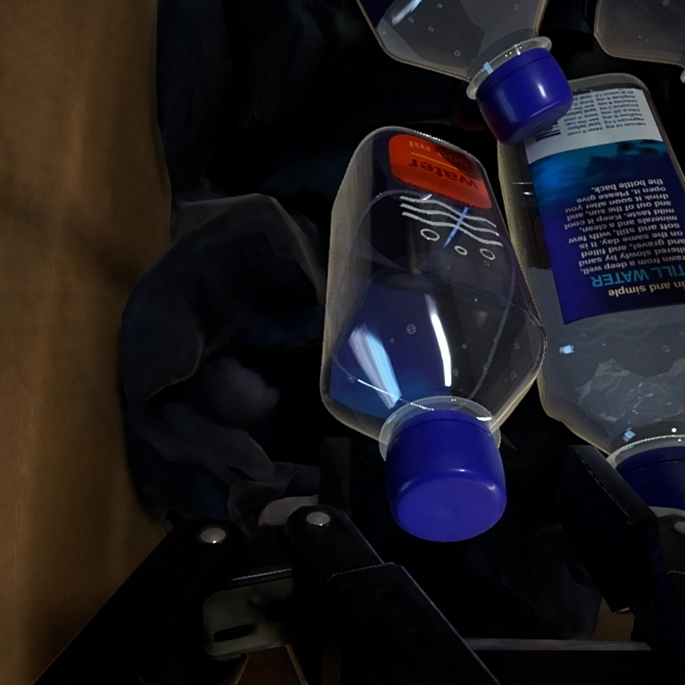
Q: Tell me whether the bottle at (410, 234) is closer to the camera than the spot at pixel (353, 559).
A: No
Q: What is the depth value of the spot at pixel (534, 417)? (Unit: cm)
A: About 23.6 centimetres
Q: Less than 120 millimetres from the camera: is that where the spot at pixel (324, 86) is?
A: No
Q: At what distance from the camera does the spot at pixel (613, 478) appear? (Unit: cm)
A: About 14.2 centimetres
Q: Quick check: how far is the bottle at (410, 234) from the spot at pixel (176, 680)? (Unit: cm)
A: About 14.3 centimetres
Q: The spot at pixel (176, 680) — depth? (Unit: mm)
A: About 93 millimetres
